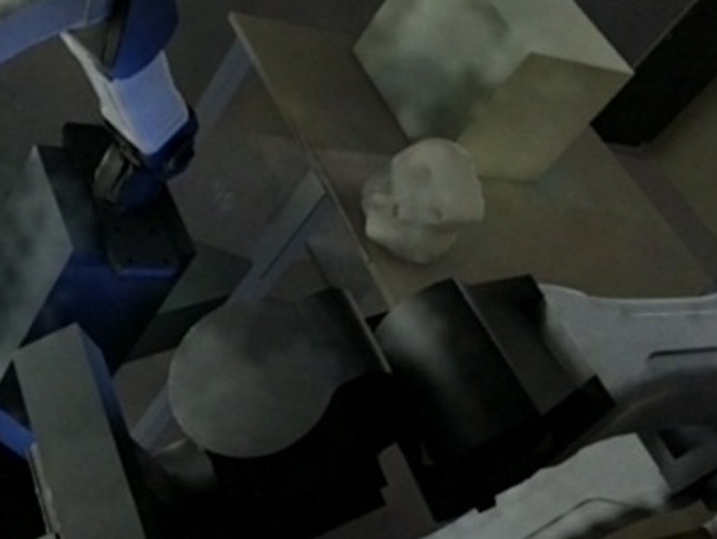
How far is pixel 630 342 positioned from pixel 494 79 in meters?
1.005

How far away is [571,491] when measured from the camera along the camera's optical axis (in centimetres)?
62.3

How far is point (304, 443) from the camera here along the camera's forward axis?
32.6 centimetres

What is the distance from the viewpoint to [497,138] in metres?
1.505

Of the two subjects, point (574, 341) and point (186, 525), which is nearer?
point (186, 525)

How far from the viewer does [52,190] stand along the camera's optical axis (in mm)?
977

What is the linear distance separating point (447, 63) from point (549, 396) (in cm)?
112.9

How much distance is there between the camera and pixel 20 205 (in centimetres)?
103.1

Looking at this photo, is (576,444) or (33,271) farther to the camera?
(33,271)

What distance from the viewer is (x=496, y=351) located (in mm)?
398

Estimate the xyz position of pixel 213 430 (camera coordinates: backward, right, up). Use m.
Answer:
(-0.328, -0.047, -0.052)

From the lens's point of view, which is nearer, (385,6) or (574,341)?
(574,341)

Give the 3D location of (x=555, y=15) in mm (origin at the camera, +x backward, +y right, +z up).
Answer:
(-1517, 283, 369)

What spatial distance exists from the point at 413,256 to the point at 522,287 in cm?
86.5

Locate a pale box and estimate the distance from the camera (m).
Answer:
(496, 45), 1.408 m

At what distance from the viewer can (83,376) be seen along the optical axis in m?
0.338

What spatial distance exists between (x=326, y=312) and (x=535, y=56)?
3.637ft

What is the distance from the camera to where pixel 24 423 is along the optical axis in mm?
1156
